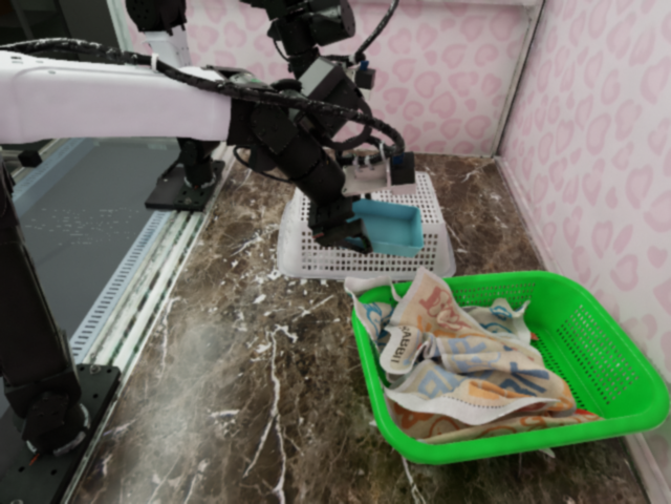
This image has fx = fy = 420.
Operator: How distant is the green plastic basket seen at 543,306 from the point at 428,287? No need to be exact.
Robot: Approx. 21 cm.
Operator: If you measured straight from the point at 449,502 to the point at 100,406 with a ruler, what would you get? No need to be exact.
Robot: Approx. 47 cm.
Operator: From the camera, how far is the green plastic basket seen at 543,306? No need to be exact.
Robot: Approx. 70 cm.
